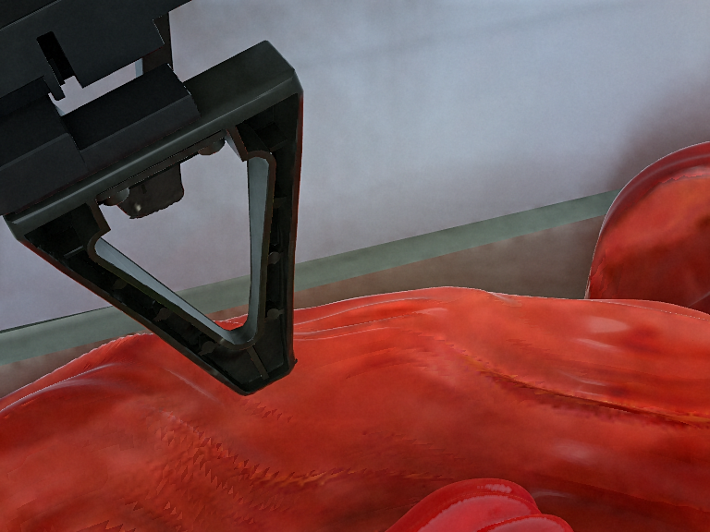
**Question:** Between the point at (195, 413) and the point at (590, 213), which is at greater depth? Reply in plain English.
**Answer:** Looking at the point at (195, 413) and the point at (590, 213), the one further back is the point at (590, 213).

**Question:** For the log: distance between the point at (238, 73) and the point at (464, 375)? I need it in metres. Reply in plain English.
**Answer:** The distance separating the point at (238, 73) and the point at (464, 375) is roughly 0.222m.

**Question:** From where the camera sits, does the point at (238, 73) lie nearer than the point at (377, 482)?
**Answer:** yes

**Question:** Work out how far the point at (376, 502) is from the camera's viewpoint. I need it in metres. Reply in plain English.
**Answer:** The point at (376, 502) sits 0.616m from the camera.

